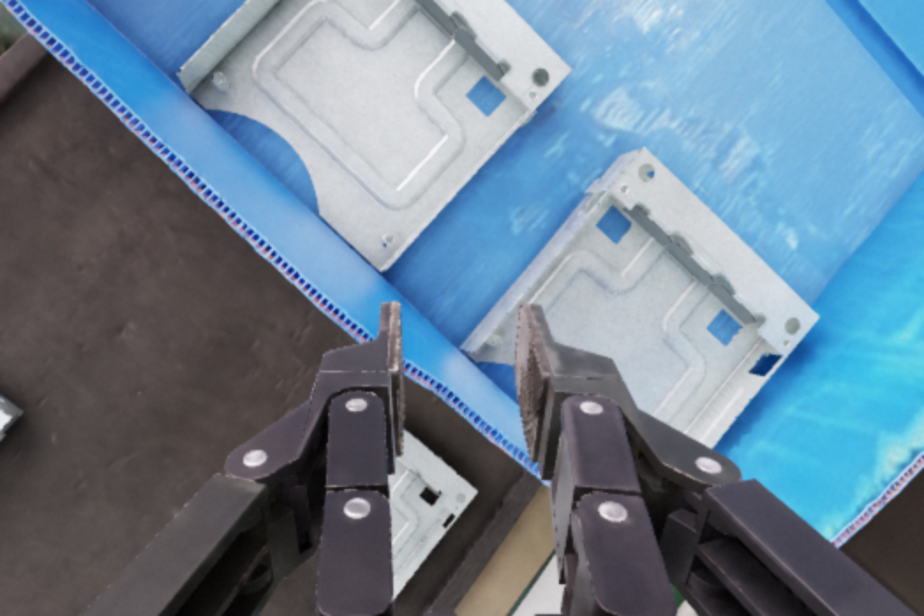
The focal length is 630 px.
the silver metal accessory at (374, 142) offset from gripper (L/R): left: 3 cm
depth at the silver metal accessory at (374, 142): 28 cm
forward distance from the gripper tips along the approach axis to the point at (764, 136): 16 cm
alignment offset from the tool axis to the point at (764, 136): right: 15 cm, then up: 2 cm
forward distance from the gripper tips along the approach axis to the point at (67, 115): 29 cm
the point at (67, 115) vertical alignment error from the gripper's centerline, hand camera: up: 1 cm
Aim at the silver metal accessory at (374, 142) image vertical direction: up
